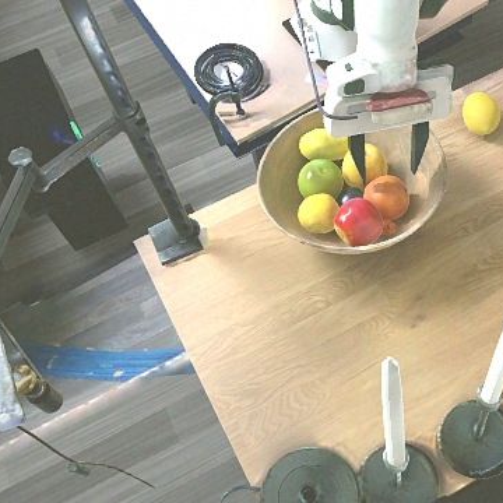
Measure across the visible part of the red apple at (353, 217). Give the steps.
Actual size ≈ 7.9 cm
Edges: (341, 205), (375, 240)
Apparent size = √((375 − 341)² + (240 − 205)²) = 49 px
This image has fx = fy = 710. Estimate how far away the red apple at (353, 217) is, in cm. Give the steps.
Depth = focal length × actual size ÷ apparent size = 710 × 7.9 ÷ 49 = 114.5 cm
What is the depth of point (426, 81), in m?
1.071
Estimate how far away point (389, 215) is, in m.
1.193
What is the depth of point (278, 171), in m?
1.241
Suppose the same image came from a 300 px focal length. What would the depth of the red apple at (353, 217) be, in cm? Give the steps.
Depth = focal length × actual size ÷ apparent size = 300 × 7.9 ÷ 49 = 48.4 cm
